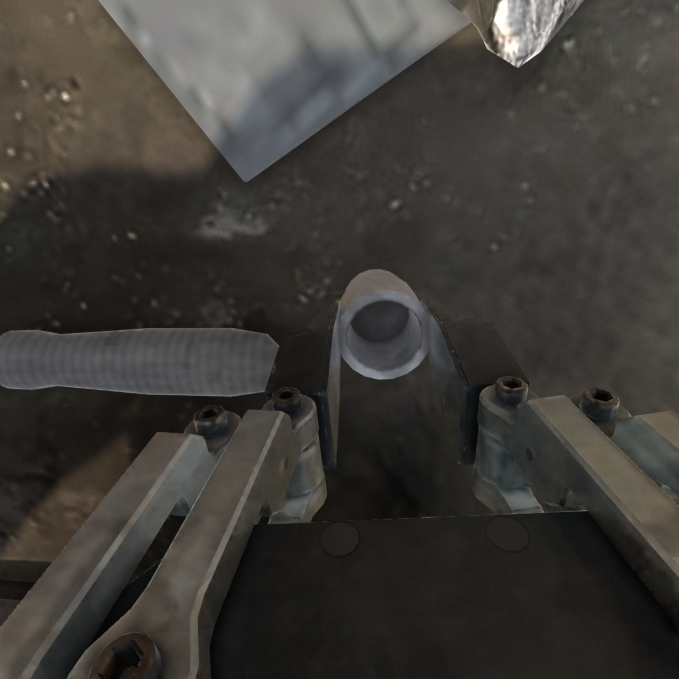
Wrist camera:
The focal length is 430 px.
The camera sees the grey ratchet wrench located at (x=136, y=350) at a depth of 193 mm.
The short grey hollow cylinder located at (x=365, y=329) has a depth from the camera of 144 mm.
The distance between the lens and point (x=153, y=459) is 58 mm.
The distance between the lens and point (x=189, y=393) is 200 mm.
As for point (x=350, y=8) and point (x=1, y=379), the farther away is point (x=1, y=379).
In camera coordinates, point (x=525, y=505) has a depth of 75 mm.
